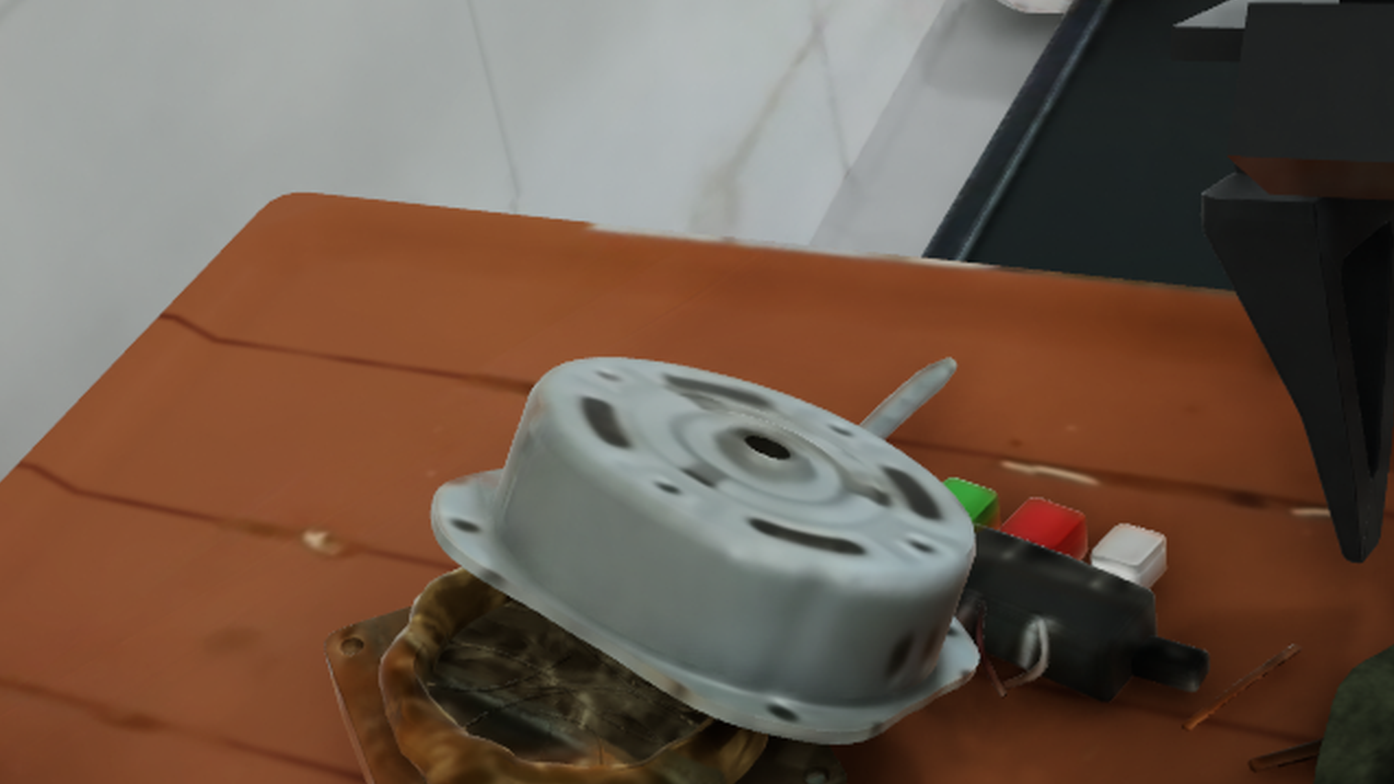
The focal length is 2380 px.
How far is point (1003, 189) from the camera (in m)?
1.167
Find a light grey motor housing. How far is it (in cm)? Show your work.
Location: (712, 513)
Opposite edges: (523, 412), (965, 683)
Size in pixels = √((965 - 523)² + (683 - 412)²) = 518 px
True size ≈ 9.1 cm
Depth = focal length × true size / size in pixels = 2380 × 9.1 / 518 = 41.8 cm
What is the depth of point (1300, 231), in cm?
39.8
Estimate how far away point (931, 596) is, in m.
0.393
